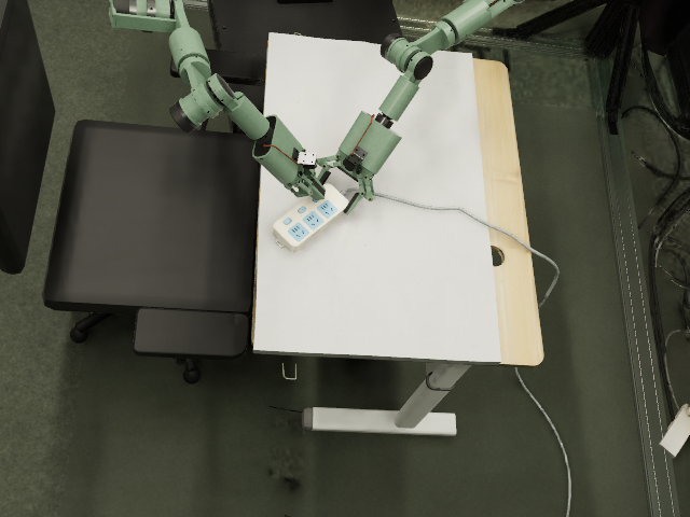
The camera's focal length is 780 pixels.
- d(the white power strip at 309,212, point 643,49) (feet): 6.3
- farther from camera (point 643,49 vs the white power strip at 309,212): point 643,49
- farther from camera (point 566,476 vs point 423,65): point 566,476
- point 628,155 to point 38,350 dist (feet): 6.5
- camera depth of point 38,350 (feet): 6.7
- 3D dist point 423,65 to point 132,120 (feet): 3.9
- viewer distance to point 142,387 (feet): 6.7
